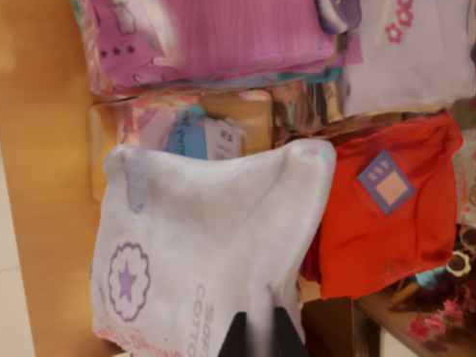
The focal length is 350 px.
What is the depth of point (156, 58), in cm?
22.2
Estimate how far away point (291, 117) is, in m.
0.447
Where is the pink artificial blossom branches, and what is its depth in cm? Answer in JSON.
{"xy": [451, 311], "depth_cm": 78.5}
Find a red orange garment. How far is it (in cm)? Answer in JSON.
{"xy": [392, 188], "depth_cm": 43.9}
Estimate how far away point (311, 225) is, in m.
0.123
